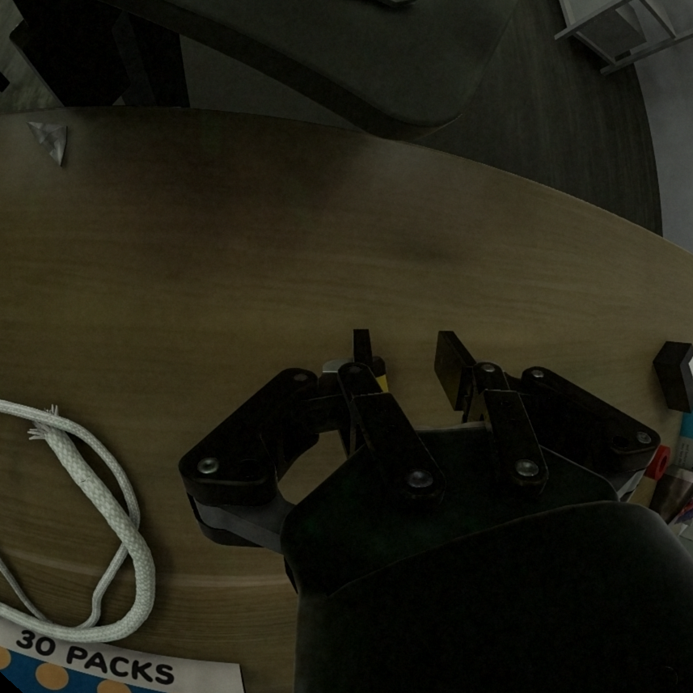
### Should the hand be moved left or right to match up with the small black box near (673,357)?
right

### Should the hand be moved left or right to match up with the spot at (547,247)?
right

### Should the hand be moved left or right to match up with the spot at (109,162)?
left

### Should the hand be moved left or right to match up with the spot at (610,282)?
right

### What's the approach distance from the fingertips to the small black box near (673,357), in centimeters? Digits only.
10

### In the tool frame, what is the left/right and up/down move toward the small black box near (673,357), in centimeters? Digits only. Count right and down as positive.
36, 9

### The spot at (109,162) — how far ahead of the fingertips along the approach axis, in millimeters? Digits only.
18

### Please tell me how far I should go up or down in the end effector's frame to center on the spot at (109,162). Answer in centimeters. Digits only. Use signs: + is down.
-10

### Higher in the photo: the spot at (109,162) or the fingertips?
the spot at (109,162)

